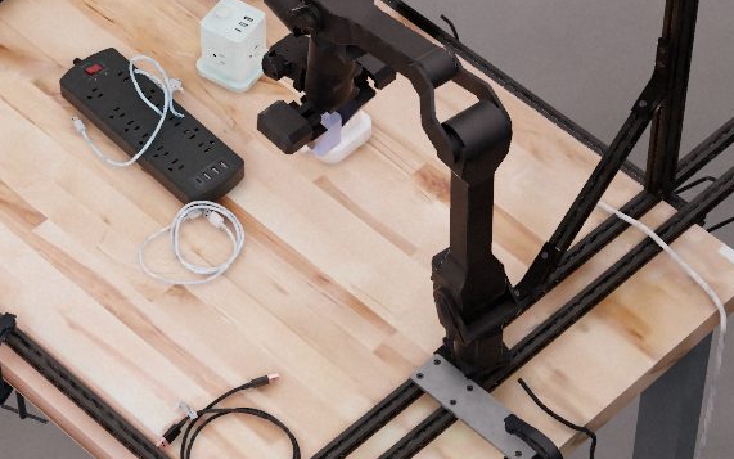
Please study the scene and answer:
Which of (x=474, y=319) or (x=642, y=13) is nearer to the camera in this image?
(x=474, y=319)

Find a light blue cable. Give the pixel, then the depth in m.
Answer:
[176, 82], 3.734 m

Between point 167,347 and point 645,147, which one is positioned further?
point 645,147

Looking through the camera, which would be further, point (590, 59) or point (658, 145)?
point (590, 59)

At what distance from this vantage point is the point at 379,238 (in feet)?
11.777

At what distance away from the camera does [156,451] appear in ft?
11.009

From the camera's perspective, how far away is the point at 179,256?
3558mm

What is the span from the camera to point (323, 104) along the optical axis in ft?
11.160

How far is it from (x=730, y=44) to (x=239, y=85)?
1.468 meters

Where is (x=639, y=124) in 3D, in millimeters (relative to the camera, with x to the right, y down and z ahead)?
(330, -128, 3451)

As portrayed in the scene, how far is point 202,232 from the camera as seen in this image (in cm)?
359.6

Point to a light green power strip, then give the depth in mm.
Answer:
(232, 62), 3719 mm

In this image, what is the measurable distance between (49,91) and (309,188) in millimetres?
383

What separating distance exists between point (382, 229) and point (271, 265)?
0.494 ft

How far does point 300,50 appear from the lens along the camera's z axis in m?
3.417

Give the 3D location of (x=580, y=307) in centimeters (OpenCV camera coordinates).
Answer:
(26.2, 9.6, 349.4)

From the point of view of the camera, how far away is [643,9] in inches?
197.54

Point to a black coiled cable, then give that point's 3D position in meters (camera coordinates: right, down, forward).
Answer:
(163, 442), at (-0.241, 0.253, 3.376)

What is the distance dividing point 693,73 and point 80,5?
143.3 cm

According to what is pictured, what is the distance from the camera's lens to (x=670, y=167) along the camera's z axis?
3589 mm
